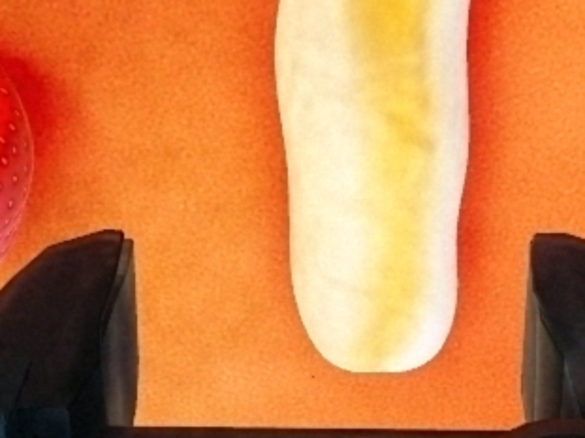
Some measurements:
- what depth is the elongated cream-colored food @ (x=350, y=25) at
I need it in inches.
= 8.7
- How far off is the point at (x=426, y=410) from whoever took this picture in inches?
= 10.9
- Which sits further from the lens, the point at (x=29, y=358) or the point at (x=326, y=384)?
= point at (x=326, y=384)
